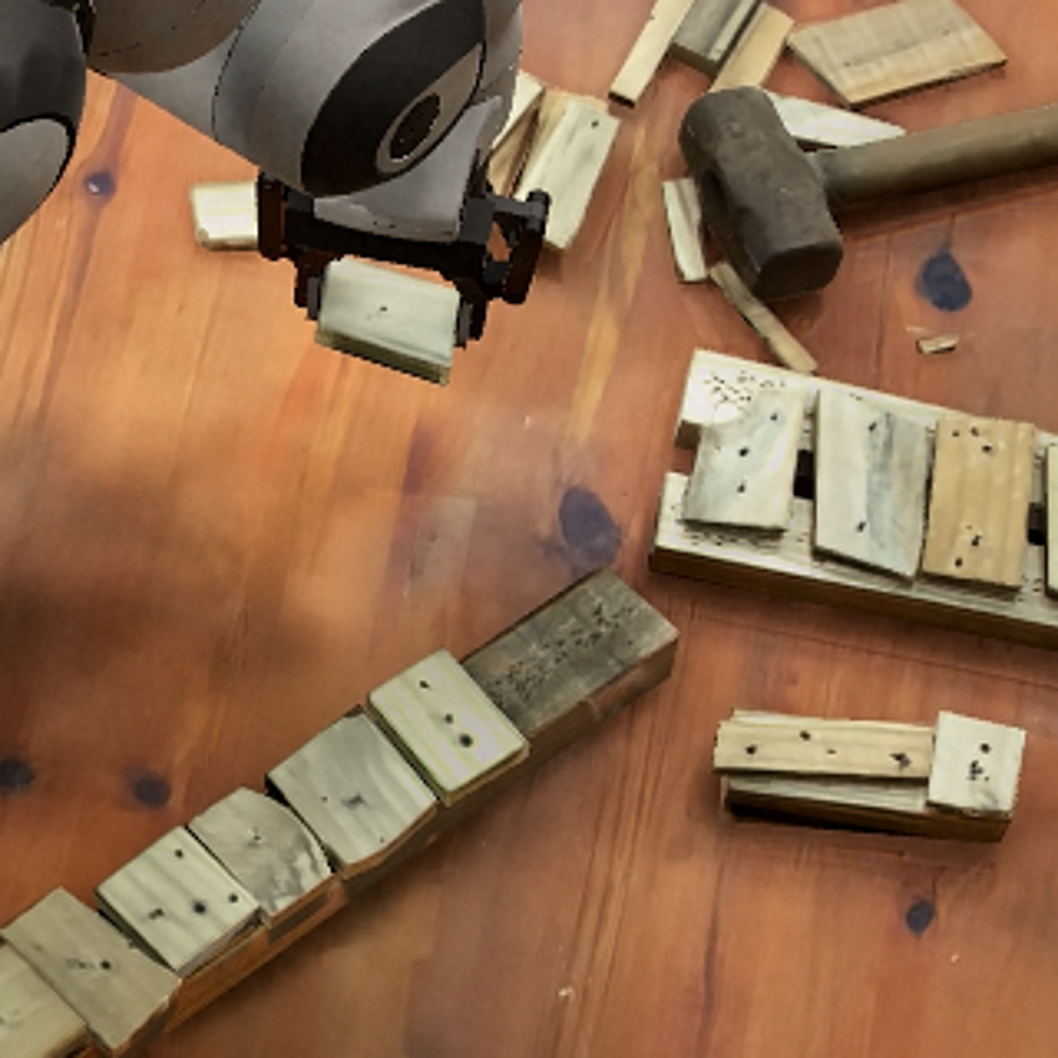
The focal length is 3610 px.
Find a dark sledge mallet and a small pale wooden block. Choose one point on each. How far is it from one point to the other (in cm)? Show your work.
Dark sledge mallet: at (768, 246), depth ~ 184.7 cm
Small pale wooden block: at (358, 299), depth ~ 175.5 cm
Difference across the image ~ 20.8 cm
Depth difference = 184.7 - 175.5 = 9.2 cm
Straight-line distance = sqrt(difference across the image**2 + depth difference**2) = sqrt(20.8**2 + 9.2**2) = 22.7 cm
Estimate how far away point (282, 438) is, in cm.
180.5
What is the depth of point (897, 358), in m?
1.87
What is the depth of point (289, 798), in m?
1.63
